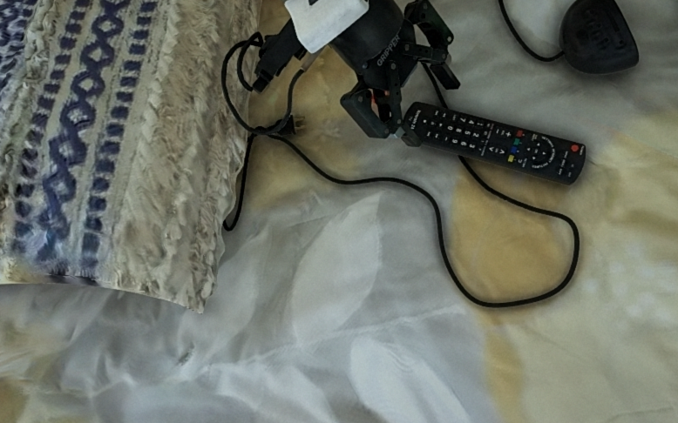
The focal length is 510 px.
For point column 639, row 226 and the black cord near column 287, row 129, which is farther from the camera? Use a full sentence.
Between point column 639, row 226 and the black cord near column 287, row 129, the more distant from the lens is the black cord near column 287, row 129.
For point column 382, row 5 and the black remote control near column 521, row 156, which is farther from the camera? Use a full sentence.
Between point column 382, row 5 and the black remote control near column 521, row 156, the more distant from the lens is the black remote control near column 521, row 156.
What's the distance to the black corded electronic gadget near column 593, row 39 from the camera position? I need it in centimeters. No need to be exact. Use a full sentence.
Seen from the camera, the black corded electronic gadget near column 593, row 39 lies at a depth of 60 centimetres.
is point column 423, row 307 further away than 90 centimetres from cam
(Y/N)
N
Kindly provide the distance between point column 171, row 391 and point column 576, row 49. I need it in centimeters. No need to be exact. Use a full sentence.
Taking depth into account, point column 171, row 391 and point column 576, row 49 are 63 centimetres apart.
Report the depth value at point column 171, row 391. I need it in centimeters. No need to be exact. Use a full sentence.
Point column 171, row 391 lies at roughly 62 centimetres from the camera.
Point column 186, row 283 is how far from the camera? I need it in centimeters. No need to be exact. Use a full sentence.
Seen from the camera, point column 186, row 283 lies at a depth of 57 centimetres.
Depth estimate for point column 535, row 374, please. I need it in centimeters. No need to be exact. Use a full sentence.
The estimated depth of point column 535, row 374 from the camera is 55 centimetres.
